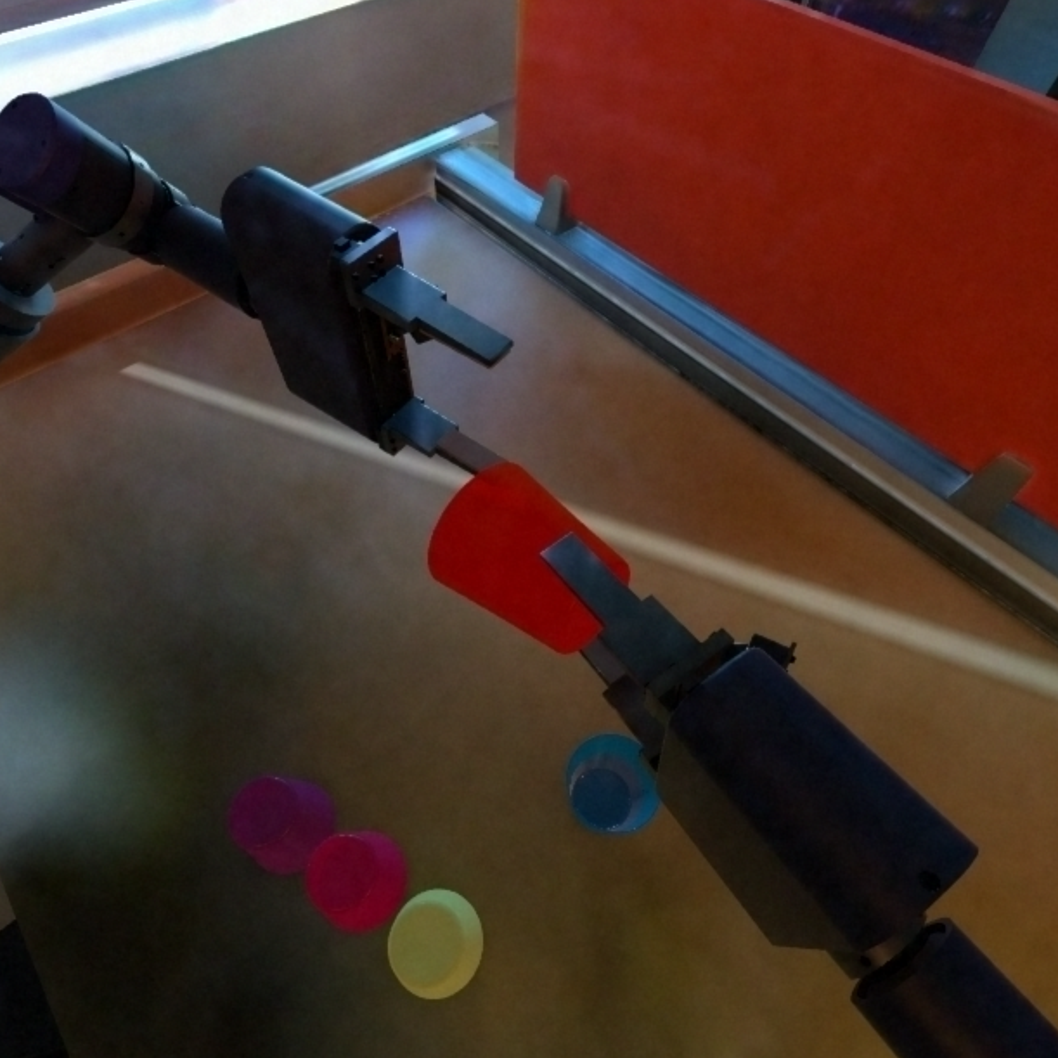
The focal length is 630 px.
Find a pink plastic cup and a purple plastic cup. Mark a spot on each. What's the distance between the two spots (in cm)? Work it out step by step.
Pink plastic cup: at (340, 887), depth: about 48.5 cm
Purple plastic cup: at (298, 811), depth: about 51.5 cm
Difference across the image: about 6.2 cm
Depth difference = 51.5 - 48.5 = 3.0 cm
Total distance = sqrt(difference across the image^2 + depth difference^2) = sqrt(6.2^2 + 3.0^2) = 6.9 cm
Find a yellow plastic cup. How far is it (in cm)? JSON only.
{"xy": [419, 944], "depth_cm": 46.6}
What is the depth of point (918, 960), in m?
0.22
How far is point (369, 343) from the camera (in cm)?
37.7
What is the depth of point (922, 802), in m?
0.19
